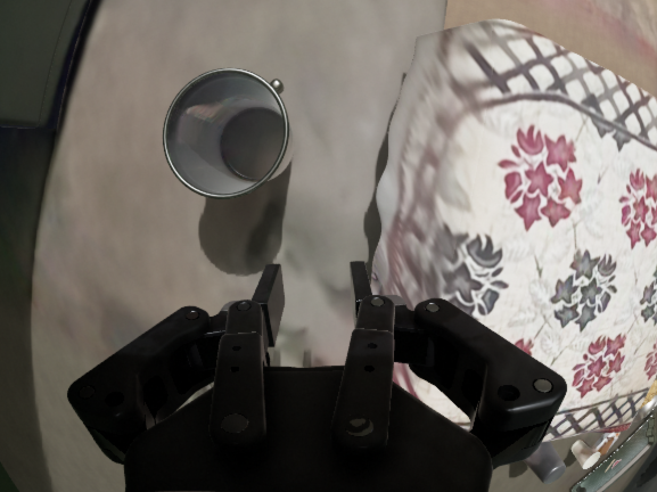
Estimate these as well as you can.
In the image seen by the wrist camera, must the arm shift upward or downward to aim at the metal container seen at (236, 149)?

Up.

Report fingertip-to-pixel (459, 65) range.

25 centimetres.

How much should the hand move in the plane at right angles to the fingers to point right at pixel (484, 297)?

Move the gripper 14 centimetres right and 7 centimetres down.

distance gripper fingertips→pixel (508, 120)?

22 centimetres in a straight line.

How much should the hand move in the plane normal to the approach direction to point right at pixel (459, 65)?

The alignment correction needed for pixel (459, 65) in gripper coordinates is 13 centimetres right and 13 centimetres up.

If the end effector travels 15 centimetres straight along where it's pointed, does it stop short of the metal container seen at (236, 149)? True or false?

true

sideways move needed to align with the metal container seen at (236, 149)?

Just about 11 centimetres left.

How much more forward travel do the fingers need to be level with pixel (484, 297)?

10 centimetres along the approach axis.

